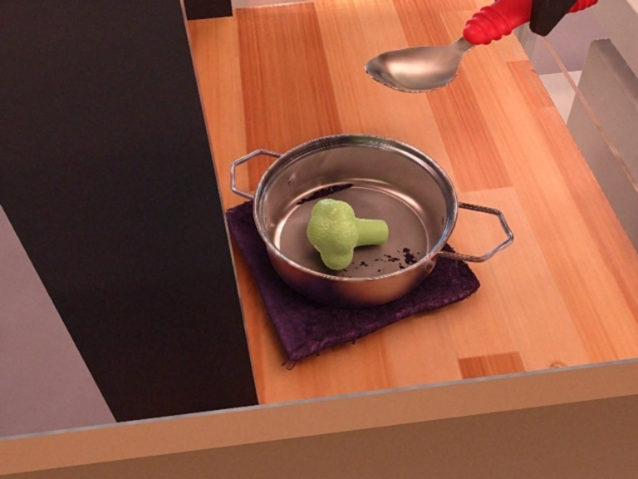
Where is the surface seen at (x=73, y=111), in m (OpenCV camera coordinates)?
(-0.064, -0.033, 0.182)

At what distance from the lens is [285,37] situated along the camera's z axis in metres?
0.51

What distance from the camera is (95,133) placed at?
18.9cm

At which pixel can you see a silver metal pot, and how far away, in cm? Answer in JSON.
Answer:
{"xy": [389, 183], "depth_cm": 38.2}

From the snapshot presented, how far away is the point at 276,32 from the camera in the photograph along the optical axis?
0.51 metres

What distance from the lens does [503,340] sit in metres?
0.33

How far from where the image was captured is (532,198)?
1.285 ft

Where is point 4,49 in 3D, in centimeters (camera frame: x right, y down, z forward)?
(-7.4, -4.5, 16.6)

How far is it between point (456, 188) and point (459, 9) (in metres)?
0.19

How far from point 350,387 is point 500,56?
27.6cm

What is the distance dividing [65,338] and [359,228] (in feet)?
2.40

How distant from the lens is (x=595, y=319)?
0.34 m

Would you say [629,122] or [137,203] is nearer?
[137,203]

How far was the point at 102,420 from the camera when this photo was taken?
87.7 cm

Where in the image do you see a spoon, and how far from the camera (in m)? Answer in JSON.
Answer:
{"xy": [396, 66], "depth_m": 0.306}

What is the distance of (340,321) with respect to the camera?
32.8 cm

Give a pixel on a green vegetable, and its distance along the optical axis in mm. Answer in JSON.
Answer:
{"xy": [336, 233], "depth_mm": 328}

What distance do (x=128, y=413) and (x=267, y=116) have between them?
0.22 meters

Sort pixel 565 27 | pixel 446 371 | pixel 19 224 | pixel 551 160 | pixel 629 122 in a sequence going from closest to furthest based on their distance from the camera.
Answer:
pixel 19 224 → pixel 446 371 → pixel 551 160 → pixel 629 122 → pixel 565 27

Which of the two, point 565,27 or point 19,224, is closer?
point 19,224
